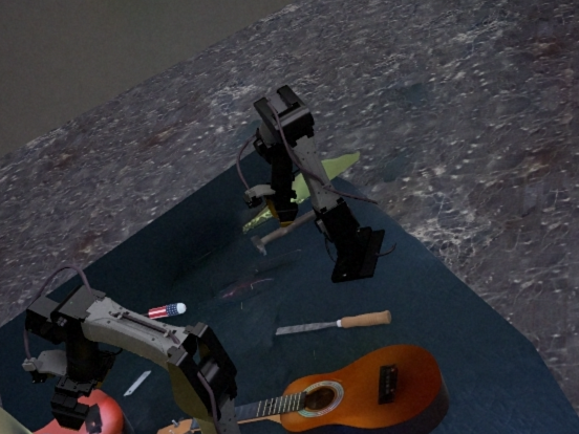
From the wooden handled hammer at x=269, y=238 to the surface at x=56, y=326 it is 107 cm.
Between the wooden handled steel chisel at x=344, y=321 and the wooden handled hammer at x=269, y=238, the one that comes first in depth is the wooden handled steel chisel.
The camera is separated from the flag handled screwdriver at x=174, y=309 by 245 cm.
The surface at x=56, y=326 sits 156 cm from the camera.
